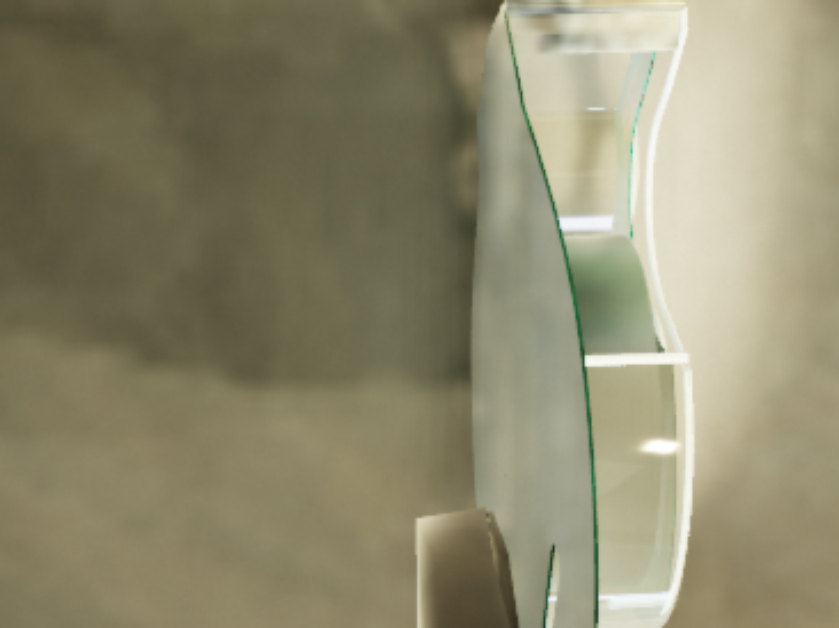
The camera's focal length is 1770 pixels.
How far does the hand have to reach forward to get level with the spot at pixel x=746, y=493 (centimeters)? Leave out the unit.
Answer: 12.6
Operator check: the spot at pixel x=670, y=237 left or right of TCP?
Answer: right
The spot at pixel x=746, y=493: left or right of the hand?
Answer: right
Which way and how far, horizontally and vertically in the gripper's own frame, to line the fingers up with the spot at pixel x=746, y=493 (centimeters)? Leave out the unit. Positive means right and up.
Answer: 3.9, -4.3
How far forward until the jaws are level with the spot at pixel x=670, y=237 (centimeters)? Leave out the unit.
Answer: 11.2
